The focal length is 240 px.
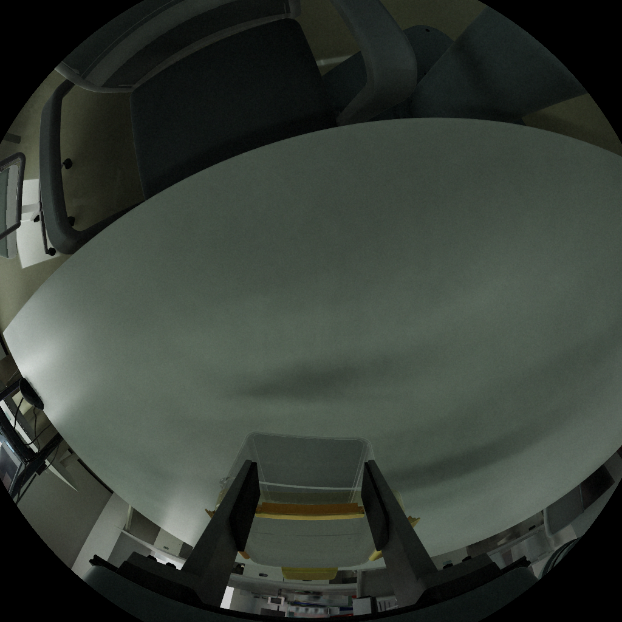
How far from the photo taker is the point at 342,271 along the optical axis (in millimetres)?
144

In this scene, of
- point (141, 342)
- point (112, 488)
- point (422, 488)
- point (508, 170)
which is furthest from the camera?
point (112, 488)

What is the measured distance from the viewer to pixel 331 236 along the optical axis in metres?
0.14

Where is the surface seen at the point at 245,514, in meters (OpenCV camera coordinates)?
(-0.033, 0.102, 0.088)

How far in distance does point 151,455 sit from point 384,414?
1.078ft

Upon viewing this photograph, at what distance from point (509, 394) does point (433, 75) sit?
50.3 cm

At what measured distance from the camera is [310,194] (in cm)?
12.8

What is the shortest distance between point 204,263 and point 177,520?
70.7 cm

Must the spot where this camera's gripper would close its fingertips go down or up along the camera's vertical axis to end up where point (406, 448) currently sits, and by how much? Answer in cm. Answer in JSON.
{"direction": "down", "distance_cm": 3.1}

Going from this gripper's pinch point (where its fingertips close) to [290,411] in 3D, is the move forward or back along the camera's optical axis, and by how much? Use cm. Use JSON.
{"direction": "forward", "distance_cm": 6.4}

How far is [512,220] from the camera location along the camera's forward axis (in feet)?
0.39

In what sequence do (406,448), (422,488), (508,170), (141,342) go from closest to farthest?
(508,170) → (141,342) → (406,448) → (422,488)

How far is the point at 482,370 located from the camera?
0.538 ft

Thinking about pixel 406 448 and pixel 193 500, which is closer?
pixel 406 448

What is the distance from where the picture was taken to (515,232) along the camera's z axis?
0.12m

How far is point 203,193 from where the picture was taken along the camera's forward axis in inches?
5.14

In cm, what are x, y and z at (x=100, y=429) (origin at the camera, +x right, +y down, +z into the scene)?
(-34.6, 19.4, 25.9)

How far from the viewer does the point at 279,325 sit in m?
0.16

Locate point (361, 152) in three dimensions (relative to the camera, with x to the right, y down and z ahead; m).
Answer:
(0.029, -0.090, 0.117)

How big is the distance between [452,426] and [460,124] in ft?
0.81

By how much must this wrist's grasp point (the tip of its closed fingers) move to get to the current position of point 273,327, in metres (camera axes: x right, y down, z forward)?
(-0.025, -0.095, 0.036)

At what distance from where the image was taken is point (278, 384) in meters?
0.18

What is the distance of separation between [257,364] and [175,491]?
36.8 cm

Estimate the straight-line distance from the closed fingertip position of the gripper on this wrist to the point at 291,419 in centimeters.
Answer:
7.1

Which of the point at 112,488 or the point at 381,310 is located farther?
the point at 112,488

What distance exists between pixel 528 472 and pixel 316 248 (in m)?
0.52

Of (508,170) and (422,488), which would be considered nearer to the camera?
(508,170)
